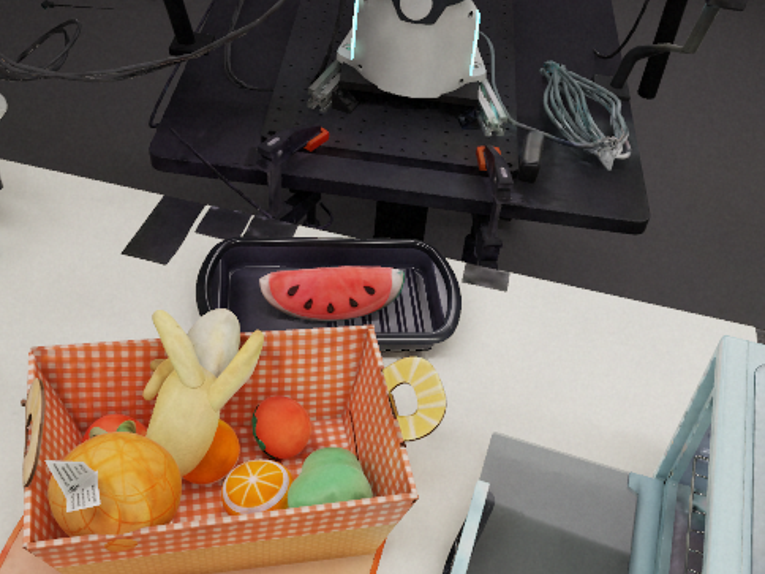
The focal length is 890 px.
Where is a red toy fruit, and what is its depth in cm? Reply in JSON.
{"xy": [278, 421], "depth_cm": 71.9}
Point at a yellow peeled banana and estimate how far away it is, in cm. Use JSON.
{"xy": [201, 364], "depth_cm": 66.1}
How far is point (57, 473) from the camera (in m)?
0.538
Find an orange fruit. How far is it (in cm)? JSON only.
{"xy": [97, 492], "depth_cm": 54.6}
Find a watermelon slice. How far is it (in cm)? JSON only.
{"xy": [378, 288], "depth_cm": 84.8}
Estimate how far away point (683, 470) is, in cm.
72.6
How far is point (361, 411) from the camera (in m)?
0.742
